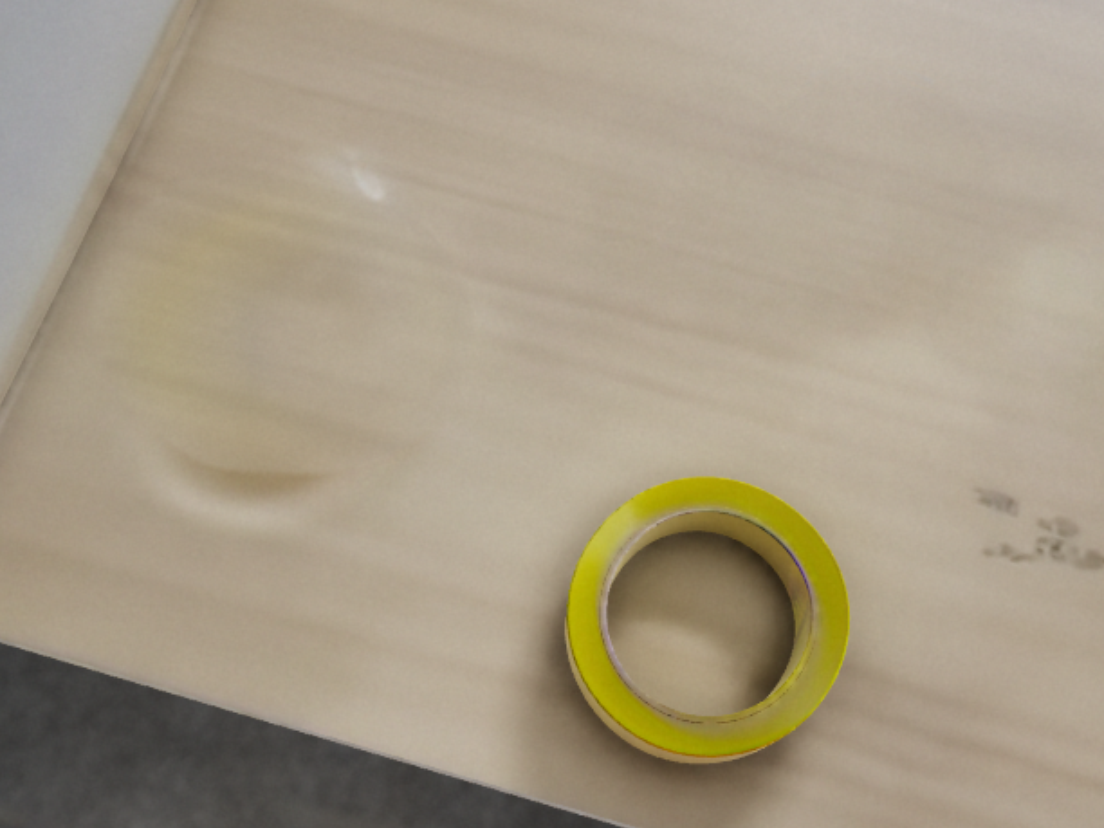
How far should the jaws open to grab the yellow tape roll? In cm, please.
The breadth of the yellow tape roll is about 10.9 cm.
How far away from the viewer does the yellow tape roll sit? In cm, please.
The yellow tape roll has a depth from the camera of 44.5 cm.
